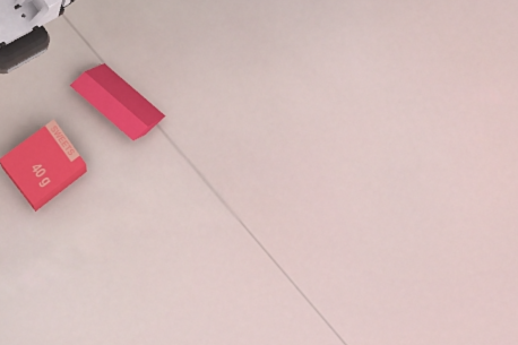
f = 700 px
From the image, the width of the red box is estimated at 6.4 cm.
The z-distance from the camera to the red box is 64.7 cm.
